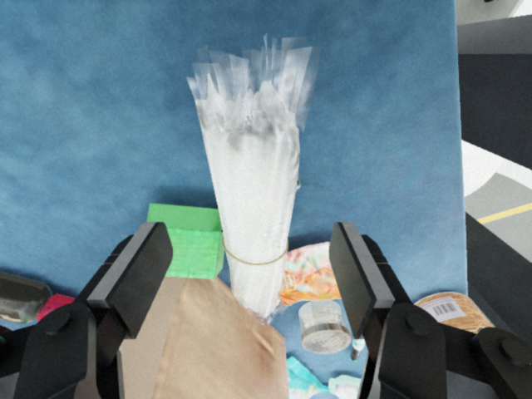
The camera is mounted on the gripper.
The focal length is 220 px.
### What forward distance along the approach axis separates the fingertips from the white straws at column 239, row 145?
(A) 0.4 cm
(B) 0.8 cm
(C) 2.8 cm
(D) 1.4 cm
C

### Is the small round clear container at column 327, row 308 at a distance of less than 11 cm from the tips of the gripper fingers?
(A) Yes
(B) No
B

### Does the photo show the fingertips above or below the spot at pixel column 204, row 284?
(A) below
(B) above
B

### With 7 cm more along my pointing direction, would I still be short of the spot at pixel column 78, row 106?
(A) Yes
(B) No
A

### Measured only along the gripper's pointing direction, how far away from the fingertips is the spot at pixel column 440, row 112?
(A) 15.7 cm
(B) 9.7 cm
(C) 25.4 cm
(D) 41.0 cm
B

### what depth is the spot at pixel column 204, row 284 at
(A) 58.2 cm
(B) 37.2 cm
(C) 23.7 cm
C

